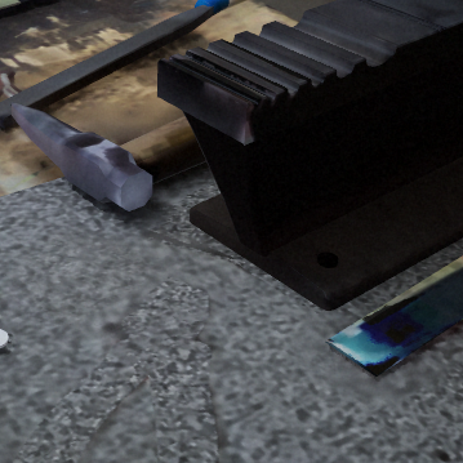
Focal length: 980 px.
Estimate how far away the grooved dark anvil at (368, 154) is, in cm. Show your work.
Physical size: about 13.9 cm
Edge pixels: (319, 5), (407, 268)
Size in the image = sqrt((407 - 319)^2 + (268 - 5)^2) = 277 px
Distance from the camera = focal length * physical size / size in the image = 980 * 13.9 / 277 = 49.2 cm
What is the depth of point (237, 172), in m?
0.456
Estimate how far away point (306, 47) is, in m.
0.454
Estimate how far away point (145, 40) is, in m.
0.799
